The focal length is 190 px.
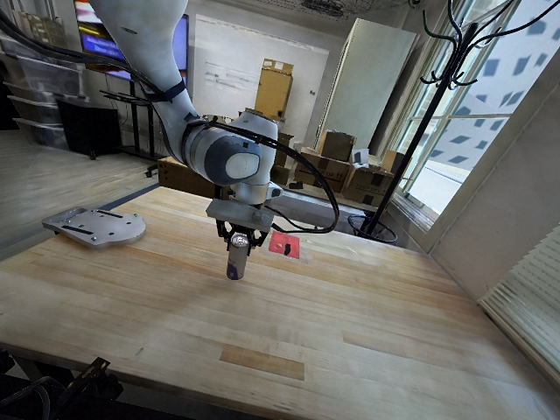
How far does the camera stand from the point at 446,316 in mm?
665

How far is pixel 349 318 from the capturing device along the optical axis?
568 mm

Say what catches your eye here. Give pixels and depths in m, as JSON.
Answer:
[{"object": "coat stand", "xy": [457, 60], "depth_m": 0.857}, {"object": "carton", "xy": [345, 144], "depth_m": 1.556}, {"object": "can", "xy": [235, 265], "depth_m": 0.524}]

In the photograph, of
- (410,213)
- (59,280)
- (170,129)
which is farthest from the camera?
(410,213)

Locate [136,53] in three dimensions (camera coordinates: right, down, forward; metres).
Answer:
(-0.181, -0.197, 0.238)

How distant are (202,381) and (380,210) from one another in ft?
3.89

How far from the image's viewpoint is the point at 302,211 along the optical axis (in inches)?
61.51

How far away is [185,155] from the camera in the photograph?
1.073 feet

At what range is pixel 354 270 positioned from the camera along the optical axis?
2.520 feet

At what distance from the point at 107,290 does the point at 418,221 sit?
1514mm

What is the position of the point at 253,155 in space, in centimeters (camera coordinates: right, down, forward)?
(-4.7, -9.6, 33.1)

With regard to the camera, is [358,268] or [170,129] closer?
[170,129]

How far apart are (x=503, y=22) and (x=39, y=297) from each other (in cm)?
226.0

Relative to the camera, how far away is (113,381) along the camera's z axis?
347 millimetres

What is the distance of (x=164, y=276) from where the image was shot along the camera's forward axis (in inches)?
21.58

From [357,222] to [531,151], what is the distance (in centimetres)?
95.1

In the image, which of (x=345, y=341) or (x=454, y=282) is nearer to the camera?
(x=345, y=341)

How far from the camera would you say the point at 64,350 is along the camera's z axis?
360 millimetres
